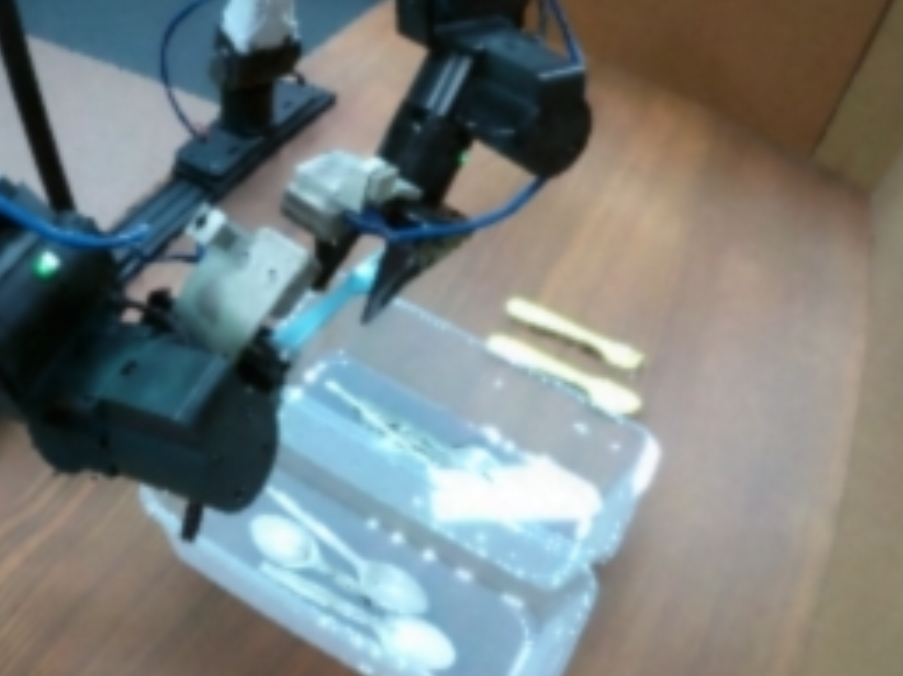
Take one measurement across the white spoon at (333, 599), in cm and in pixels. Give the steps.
Actual size ≈ 16.8 cm
Edge pixels: (262, 564), (454, 660)
Size in the image = sqrt((454 - 262)^2 + (660 - 564)^2) = 215 px
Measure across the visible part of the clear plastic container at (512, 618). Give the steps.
Actual size ≈ 14.8 cm
Edge pixels: (315, 645), (412, 468)
Size in the image = sqrt((412 - 315)^2 + (645 - 468)^2) = 202 px
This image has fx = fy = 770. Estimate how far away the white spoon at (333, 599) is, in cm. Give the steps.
Depth = focal length * actual size / size in the image = 770 * 16.8 / 215 = 60.2 cm
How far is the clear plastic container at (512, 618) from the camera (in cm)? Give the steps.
Depth = focal length * actual size / size in the image = 770 * 14.8 / 202 = 56.4 cm
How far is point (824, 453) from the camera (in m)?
0.707
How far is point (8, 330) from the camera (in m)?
0.289
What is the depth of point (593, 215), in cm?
88.8
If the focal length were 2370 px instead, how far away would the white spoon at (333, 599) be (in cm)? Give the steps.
Depth = focal length * actual size / size in the image = 2370 * 16.8 / 215 = 185.2 cm
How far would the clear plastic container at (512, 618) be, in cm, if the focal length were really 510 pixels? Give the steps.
Depth = focal length * actual size / size in the image = 510 * 14.8 / 202 = 37.4 cm
